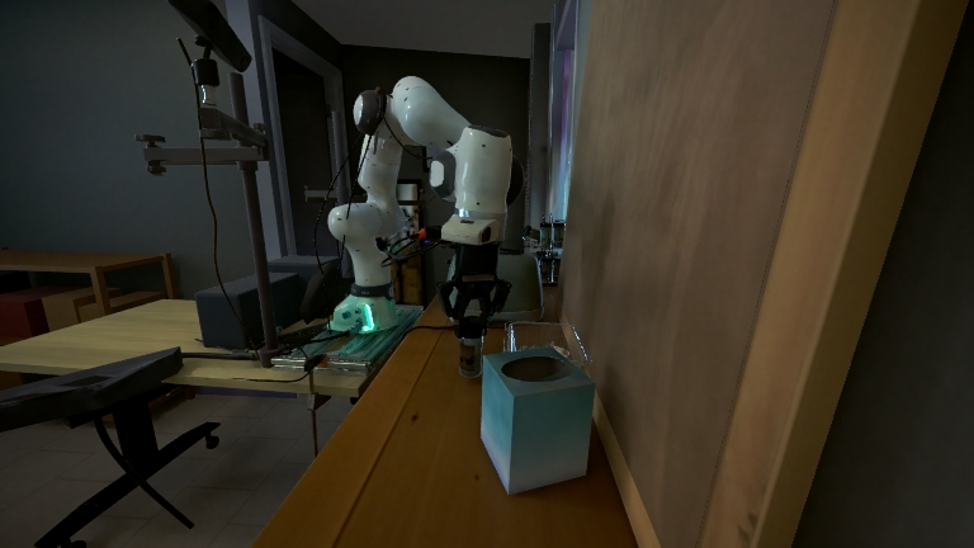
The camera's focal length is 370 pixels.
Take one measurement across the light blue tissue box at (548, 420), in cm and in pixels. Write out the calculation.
Actual span ≈ 15.0 cm
Opposite edges: (482, 419), (592, 422)
Span in the image = sqrt((592 - 482)^2 + (422 - 419)^2) = 110 px
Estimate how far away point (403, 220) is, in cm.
119.9
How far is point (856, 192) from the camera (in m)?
0.17
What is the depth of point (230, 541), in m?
1.33
